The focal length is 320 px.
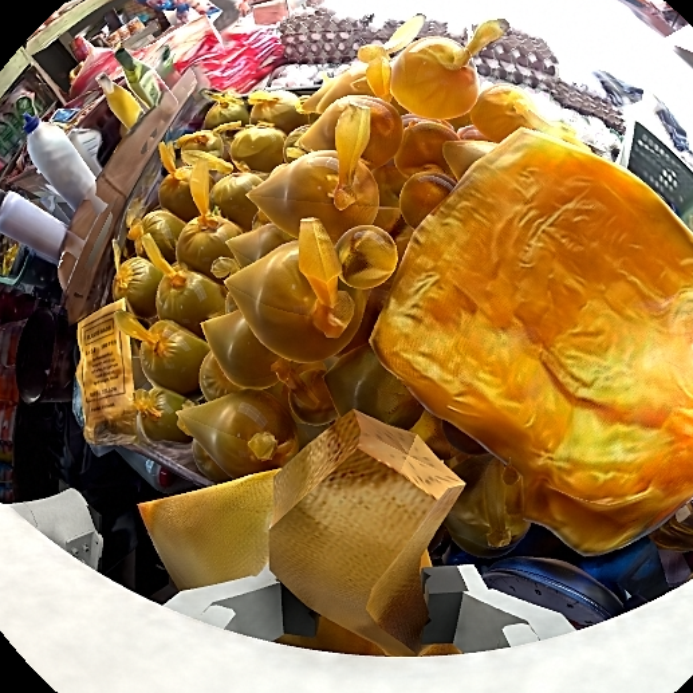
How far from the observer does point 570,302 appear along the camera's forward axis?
0.836 ft

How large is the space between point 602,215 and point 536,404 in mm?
214

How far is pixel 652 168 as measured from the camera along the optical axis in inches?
13.29

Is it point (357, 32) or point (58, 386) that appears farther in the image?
point (357, 32)

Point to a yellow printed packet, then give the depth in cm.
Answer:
(99, 401), 43.7 cm

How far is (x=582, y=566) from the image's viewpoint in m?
0.19

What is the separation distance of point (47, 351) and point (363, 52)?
910mm

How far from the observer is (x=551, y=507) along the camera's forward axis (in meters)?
0.23

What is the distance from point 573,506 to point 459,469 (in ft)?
0.44

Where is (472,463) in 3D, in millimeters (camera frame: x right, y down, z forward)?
(138, 129, 314)

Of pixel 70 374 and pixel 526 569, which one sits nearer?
pixel 526 569

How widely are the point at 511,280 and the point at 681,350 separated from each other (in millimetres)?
204

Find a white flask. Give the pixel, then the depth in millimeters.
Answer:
[31,231], 331 millimeters

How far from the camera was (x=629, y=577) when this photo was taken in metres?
0.14

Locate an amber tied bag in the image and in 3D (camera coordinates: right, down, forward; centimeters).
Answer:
(300, 306), at (-4.0, -3.5, 27.2)

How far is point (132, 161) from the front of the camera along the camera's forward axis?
0.50m

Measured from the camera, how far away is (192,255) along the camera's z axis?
0.49m

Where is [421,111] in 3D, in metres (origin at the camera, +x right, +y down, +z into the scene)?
(0.086, -0.284, 0.303)

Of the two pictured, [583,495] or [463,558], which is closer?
[583,495]

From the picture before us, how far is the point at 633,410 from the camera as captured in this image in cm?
19.1
